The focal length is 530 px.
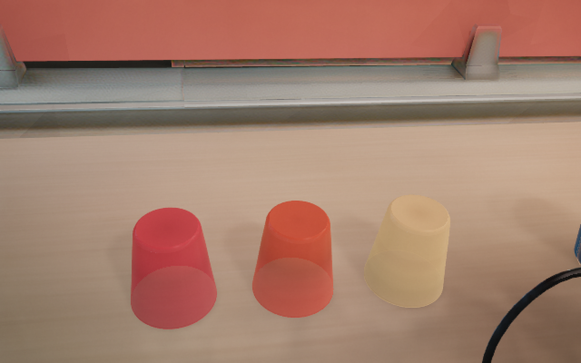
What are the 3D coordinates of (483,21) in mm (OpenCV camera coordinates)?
(281, -233, 774)

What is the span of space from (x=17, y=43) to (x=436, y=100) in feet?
1.920

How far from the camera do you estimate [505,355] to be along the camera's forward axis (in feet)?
1.492

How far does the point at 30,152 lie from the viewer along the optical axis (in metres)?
0.666

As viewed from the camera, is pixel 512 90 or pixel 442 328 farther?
pixel 512 90

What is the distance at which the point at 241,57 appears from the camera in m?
0.752

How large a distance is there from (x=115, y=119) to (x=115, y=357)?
1.284ft

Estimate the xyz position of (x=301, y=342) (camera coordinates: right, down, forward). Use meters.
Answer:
(0.010, 0.138, 0.454)

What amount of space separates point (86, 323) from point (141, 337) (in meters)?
0.051

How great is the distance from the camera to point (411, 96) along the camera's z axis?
31.02 inches

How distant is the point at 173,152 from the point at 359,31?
312 mm

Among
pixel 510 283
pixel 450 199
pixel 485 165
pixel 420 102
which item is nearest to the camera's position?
pixel 510 283

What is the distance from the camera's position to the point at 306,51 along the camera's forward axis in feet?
2.496

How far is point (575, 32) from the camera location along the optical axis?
0.808 metres

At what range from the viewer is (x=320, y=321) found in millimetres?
473

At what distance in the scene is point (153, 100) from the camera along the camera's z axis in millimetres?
734

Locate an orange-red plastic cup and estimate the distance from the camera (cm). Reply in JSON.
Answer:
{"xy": [280, 280], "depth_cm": 45.8}

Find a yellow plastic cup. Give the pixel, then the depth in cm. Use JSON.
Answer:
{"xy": [419, 234], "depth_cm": 45.4}

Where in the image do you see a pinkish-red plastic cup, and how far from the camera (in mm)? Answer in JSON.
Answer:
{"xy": [167, 262], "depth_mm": 424}

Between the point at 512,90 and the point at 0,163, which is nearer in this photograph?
the point at 0,163
